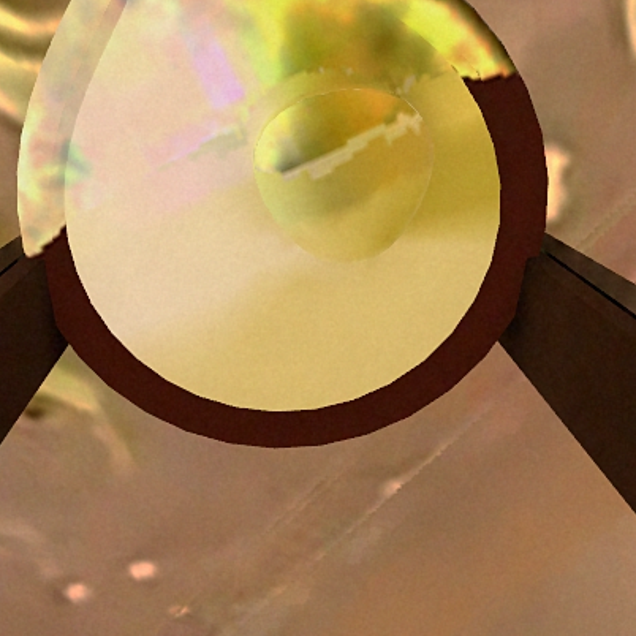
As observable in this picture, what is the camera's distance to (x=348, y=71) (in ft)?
0.216

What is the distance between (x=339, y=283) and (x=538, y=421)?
0.097m

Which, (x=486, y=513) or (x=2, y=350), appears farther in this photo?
(x=486, y=513)

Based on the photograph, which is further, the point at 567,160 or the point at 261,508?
the point at 261,508

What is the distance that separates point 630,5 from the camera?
0.115 m

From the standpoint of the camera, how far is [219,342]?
0.082m

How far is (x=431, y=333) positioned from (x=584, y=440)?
0.026 m

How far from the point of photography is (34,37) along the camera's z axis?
0.329ft

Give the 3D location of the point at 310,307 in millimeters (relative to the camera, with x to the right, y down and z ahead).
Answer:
(-1, -2, 81)

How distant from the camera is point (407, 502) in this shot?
0.523 feet

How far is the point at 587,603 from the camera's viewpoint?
0.131 meters

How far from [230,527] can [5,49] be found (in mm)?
127

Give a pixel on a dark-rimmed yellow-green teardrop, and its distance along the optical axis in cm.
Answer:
(228, 274), 7.7 cm

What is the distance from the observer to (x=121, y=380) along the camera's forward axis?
0.262ft

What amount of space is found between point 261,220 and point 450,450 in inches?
4.03

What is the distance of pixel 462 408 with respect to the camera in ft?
0.490

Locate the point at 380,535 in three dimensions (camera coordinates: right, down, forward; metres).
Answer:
(0.017, 0.061, 0.163)

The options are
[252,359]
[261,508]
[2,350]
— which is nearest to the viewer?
[2,350]
